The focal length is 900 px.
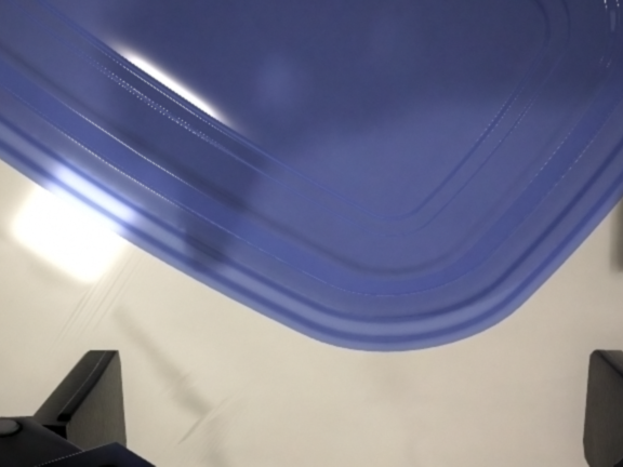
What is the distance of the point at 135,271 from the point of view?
0.203 metres

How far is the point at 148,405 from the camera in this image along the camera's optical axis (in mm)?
217

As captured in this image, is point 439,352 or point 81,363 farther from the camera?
point 439,352

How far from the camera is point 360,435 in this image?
0.220 meters

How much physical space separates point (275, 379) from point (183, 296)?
3.0cm

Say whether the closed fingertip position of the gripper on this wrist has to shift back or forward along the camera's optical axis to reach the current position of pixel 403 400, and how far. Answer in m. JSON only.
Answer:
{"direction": "forward", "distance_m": 0.035}

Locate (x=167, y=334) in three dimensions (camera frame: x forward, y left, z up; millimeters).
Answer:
(209, 34, -24)

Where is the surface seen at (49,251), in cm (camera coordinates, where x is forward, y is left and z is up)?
(20.1, 5.9, -0.4)

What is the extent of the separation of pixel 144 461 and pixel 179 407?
117 millimetres

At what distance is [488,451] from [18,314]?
118 millimetres

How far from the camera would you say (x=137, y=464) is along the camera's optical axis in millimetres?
101

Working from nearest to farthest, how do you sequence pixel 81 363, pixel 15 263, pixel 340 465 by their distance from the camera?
pixel 81 363
pixel 15 263
pixel 340 465

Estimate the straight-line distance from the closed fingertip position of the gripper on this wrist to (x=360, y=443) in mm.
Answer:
46

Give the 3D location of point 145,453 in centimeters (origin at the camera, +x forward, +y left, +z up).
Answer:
(22.2, 4.1, -5.5)

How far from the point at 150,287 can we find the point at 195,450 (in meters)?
0.046

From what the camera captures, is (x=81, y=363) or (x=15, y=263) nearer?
(x=81, y=363)

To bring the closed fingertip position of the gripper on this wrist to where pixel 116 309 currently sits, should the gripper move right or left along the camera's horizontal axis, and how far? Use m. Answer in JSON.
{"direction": "left", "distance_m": 0.053}

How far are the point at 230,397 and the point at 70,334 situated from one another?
4.1 centimetres

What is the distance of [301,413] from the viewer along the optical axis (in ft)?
0.714

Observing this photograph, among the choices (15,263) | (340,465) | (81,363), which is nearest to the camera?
(81,363)

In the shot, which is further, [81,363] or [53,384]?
[53,384]

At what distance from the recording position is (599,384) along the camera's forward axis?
0.160 m

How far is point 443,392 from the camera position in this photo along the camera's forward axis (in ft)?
0.706

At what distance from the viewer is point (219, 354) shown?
0.211m

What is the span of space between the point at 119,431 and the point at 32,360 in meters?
0.058

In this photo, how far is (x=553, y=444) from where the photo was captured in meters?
0.221

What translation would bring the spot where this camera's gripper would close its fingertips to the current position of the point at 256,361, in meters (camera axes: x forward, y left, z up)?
(0.031, 0.021, -0.002)
